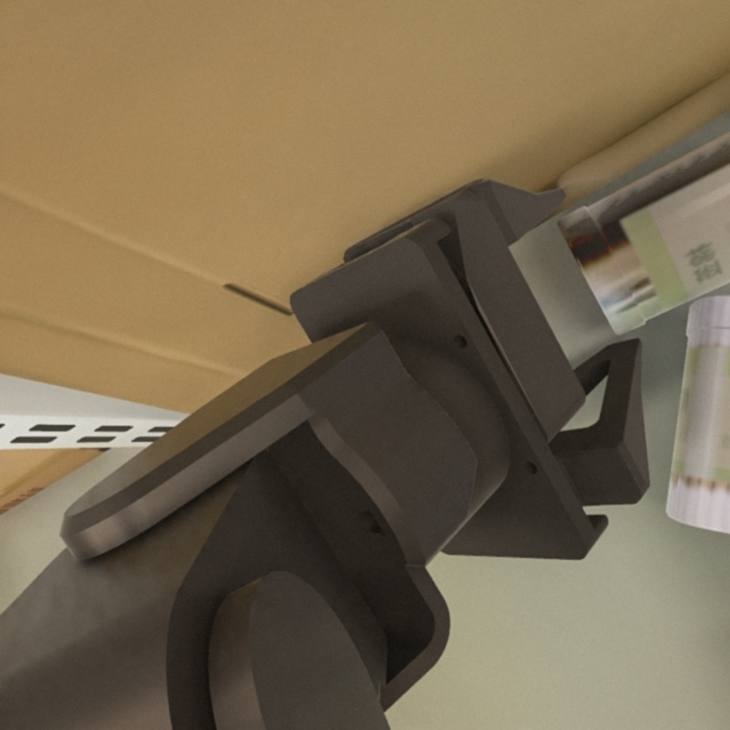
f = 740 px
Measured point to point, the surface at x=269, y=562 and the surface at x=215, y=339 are 162 mm apart.
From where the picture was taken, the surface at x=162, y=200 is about 205 mm away.
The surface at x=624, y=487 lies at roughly 221 mm from the camera.
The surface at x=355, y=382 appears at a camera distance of 171 mm.
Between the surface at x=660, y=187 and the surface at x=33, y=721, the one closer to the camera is the surface at x=33, y=721.
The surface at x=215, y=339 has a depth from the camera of 289 mm.
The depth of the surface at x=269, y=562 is 138 mm.
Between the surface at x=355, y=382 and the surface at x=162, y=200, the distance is 80 mm.
